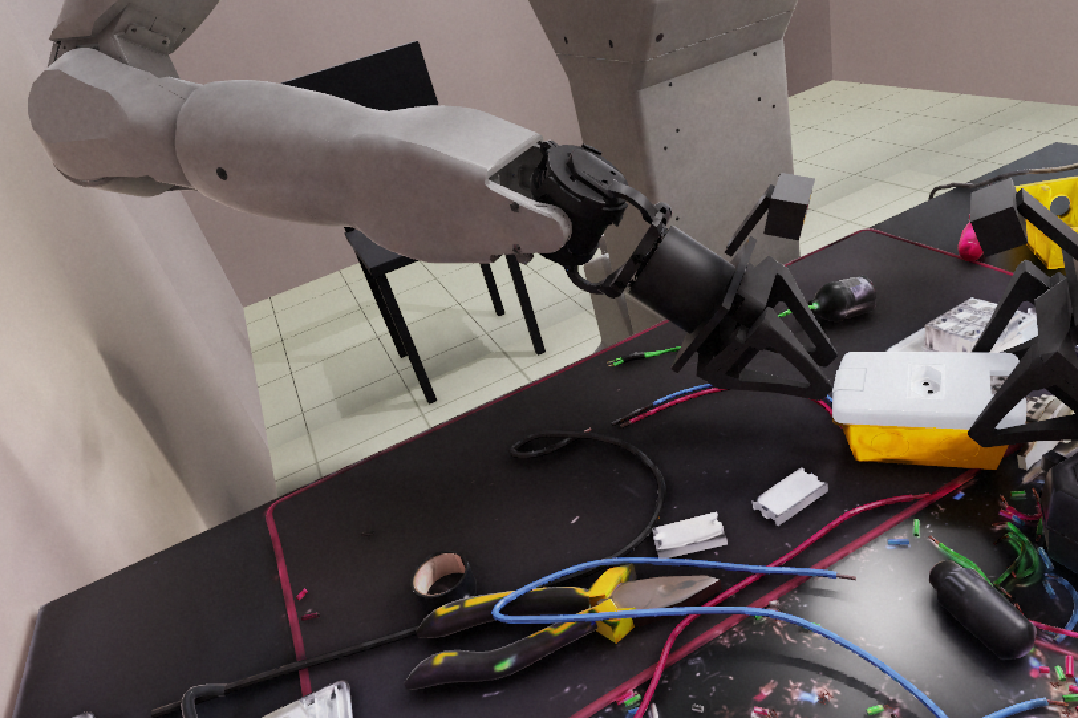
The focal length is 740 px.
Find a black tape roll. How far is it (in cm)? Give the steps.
Pixel: (422, 572)
Edge pixels: (413, 591), (469, 567)
Apparent size = sqrt((469 - 413)^2 + (591 - 567)^2) = 61 px
Physical size ≈ 4.0 cm
Depth = focal length * physical size / apparent size = 740 * 4.0 / 61 = 48.5 cm
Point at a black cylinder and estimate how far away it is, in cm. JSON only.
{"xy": [979, 595], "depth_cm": 39.7}
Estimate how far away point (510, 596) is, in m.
0.47
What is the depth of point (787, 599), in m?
0.45
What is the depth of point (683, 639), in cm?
44.2
